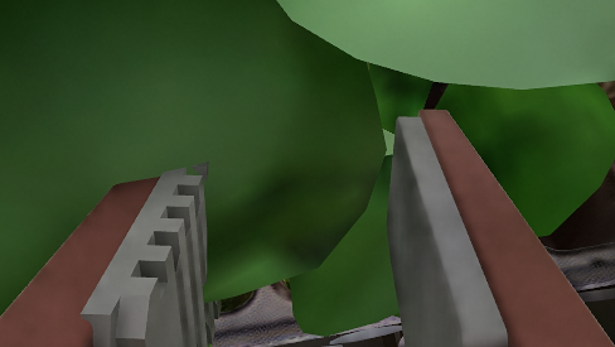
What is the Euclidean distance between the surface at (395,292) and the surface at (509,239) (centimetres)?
2.6 cm.

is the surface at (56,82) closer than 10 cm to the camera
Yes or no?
Yes.

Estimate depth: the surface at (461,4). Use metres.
0.044 m.

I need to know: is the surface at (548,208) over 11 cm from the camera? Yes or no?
No.

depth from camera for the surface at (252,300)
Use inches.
6.9 in.

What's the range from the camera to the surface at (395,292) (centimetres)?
6.9 cm.

